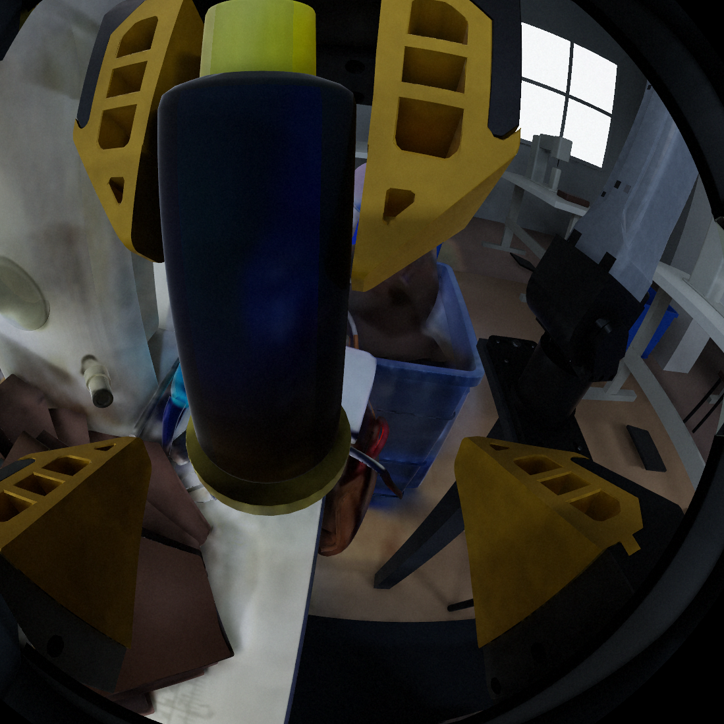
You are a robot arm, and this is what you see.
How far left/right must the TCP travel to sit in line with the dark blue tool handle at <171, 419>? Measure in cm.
Close to 10.7 cm to the left.
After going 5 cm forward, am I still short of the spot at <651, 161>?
yes
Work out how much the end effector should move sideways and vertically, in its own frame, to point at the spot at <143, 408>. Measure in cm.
The sideways and vertical offset from the gripper's axis to the spot at <143, 408> is 13.1 cm to the left and 8.8 cm down.
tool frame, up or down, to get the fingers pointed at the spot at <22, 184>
In the gripper's frame, the vertical direction toward the spot at <22, 184> is up.
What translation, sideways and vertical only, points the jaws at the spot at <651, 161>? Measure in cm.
It needs 22.0 cm to the right and 11.9 cm up.
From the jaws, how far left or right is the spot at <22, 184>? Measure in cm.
From here, 13.0 cm to the left.
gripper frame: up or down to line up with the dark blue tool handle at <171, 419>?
In gripper coordinates, the vertical direction toward the dark blue tool handle at <171, 419> is down.
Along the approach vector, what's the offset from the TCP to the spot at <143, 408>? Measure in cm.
12.5 cm along the approach axis.
